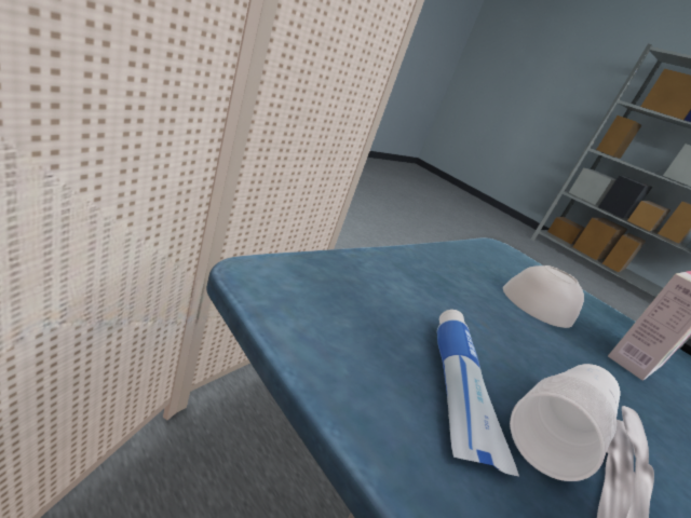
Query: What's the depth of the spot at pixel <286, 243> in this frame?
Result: around 113.3 cm
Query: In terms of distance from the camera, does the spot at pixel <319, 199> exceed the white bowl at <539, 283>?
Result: yes
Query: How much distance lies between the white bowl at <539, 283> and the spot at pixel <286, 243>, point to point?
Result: around 67.7 cm
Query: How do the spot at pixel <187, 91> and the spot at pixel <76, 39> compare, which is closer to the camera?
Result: the spot at pixel <76, 39>
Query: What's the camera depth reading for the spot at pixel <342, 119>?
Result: around 103.8 cm
